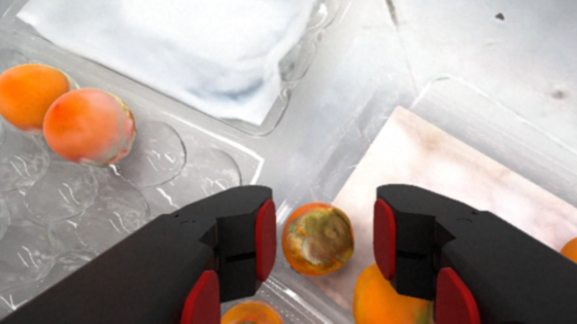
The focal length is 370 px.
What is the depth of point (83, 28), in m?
0.265
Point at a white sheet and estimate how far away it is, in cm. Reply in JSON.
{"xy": [218, 57], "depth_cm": 26.6}
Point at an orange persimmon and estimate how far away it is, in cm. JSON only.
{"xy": [314, 239], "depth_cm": 19.1}
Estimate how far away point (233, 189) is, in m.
0.193
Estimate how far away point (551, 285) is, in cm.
9.3
